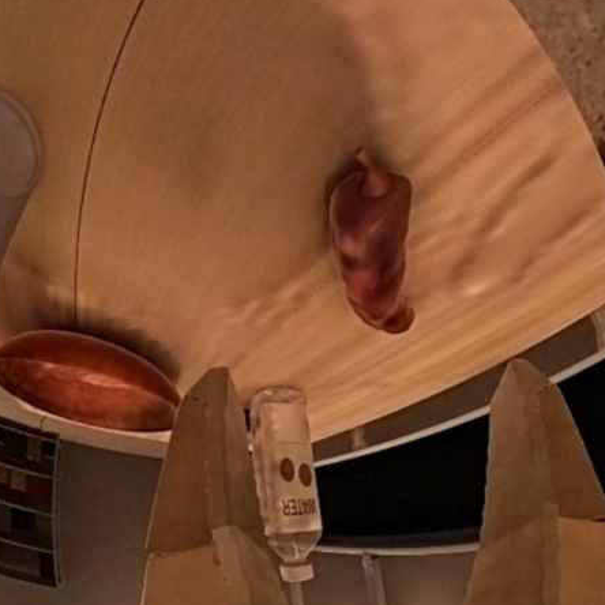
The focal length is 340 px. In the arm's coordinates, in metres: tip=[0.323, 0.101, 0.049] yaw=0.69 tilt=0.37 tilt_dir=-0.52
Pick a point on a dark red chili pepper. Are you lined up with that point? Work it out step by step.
Dark red chili pepper: pixel (371, 241)
Where the gripper would land: (344, 226)
Offset right in the picture ≈ 0.010 m
Offset up in the picture ≈ -0.003 m
Picture right, in the arm's axes = (cos(yaw), sin(yaw)) = (cos(0.69), sin(0.69)) = (0.771, 0.637)
Picture up, in the arm's axes = (-sin(yaw), cos(yaw)) = (-0.637, 0.771)
Move = offset right · picture right + offset up · picture up = 0.010 · (0.771, 0.637) + (-0.003) · (-0.637, 0.771) = (0.010, 0.004) m
New position = tip + move = (0.323, 0.101) + (0.010, 0.004) = (0.333, 0.105) m
Length of the move = √(0.010² + 0.004²) = 0.011 m
Lined up (within 0.02 m)? 0.011 < 0.02, so yes
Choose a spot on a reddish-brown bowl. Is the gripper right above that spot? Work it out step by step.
Reddish-brown bowl: pixel (18, 367)
Where the gripper would land: (344, 226)
Offset right in the picture ≈ -0.336 m
Offset up in the picture ≈ -0.117 m
Picture right, in the arm's axes = (cos(yaw), sin(yaw)) = (cos(0.69), sin(0.69)) = (0.771, 0.637)
Picture up, in the arm's axes = (-sin(yaw), cos(yaw)) = (-0.637, 0.771)
Move = offset right · picture right + offset up · picture up = -0.336 · (0.771, 0.637) + (-0.117) · (-0.637, 0.771) = (-0.185, -0.304) m
New position = tip + move = (0.323, 0.101) + (-0.185, -0.304) = (0.138, -0.203) m
Length of the move = √((-0.185)² + (-0.304)²) = 0.356 m
Lined up (within 0.02 m)? 0.356 ≥ 0.02, so no
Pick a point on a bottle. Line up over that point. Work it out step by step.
Bottle: pixel (281, 420)
Where the gripper would land: (344, 226)
Offset right in the picture ≈ -0.078 m
Offset up in the picture ≈ -0.260 m
Picture right, in the arm's axes = (cos(yaw), sin(yaw)) = (cos(0.69), sin(0.69)) = (0.771, 0.637)
Picture up, in the arm's axes = (-sin(yaw), cos(yaw)) = (-0.637, 0.771)
Move = offset right · picture right + offset up · picture up = -0.078 · (0.771, 0.637) + (-0.260) · (-0.637, 0.771) = (0.105, -0.250) m
New position = tip + move = (0.323, 0.101) + (0.105, -0.250) = (0.428, -0.149) m
Length of the move = √(0.105² + (-0.250)²) = 0.271 m
Lined up already (within 0.02 m)? 0.271 ≥ 0.02, so no
